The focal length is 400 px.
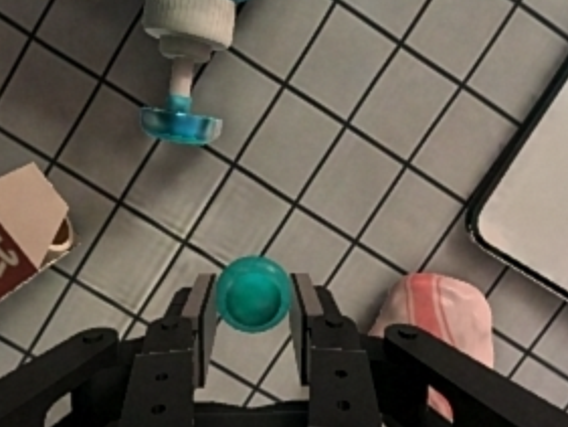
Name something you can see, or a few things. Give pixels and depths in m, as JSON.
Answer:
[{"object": "small teal disc", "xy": [241, 288], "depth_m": 0.148}]

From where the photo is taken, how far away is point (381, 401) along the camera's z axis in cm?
10.9

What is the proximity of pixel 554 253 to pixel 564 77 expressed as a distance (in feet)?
0.29

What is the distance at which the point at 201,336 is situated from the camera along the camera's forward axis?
0.393 ft

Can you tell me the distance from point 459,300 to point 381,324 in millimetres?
40

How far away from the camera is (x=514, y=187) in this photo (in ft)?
0.67

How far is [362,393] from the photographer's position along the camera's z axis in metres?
0.08

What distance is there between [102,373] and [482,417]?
8.4 cm

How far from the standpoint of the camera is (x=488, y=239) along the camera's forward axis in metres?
0.21

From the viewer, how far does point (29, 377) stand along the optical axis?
88 mm

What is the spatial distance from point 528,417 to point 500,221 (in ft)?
0.48

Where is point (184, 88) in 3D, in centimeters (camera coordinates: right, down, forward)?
(-4.2, -5.4, 15.8)

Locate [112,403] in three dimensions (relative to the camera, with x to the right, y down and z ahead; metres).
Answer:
(-0.043, 0.045, 0.103)

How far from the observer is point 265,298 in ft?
0.49

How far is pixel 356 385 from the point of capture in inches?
3.17
